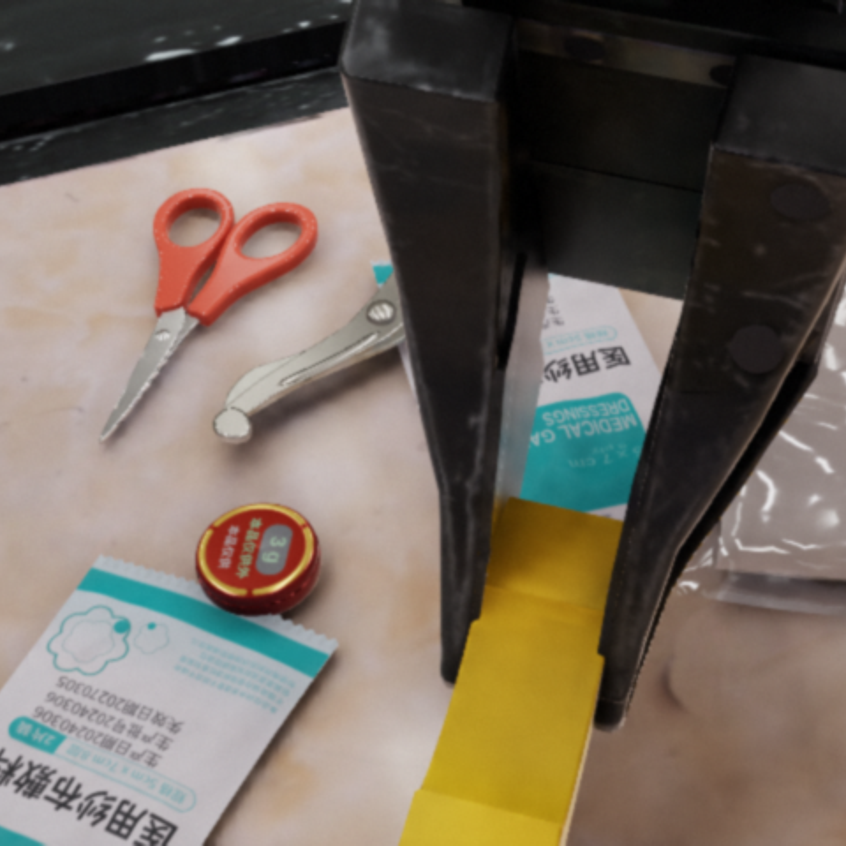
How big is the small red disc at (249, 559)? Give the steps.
Real size ≈ 2.7 cm
Edges: (195, 559), (322, 559)
Size in pixels = 322 − 195 = 127 px
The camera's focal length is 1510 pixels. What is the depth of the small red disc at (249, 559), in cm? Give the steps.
Depth = focal length × real size ÷ size in pixels = 1510 × 2.7 ÷ 127 = 32.1 cm
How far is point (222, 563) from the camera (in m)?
0.323
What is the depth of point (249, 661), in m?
0.312
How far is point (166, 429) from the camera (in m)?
0.362
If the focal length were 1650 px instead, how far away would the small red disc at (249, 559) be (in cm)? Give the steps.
Depth = focal length × real size ÷ size in pixels = 1650 × 2.7 ÷ 127 = 35.1 cm
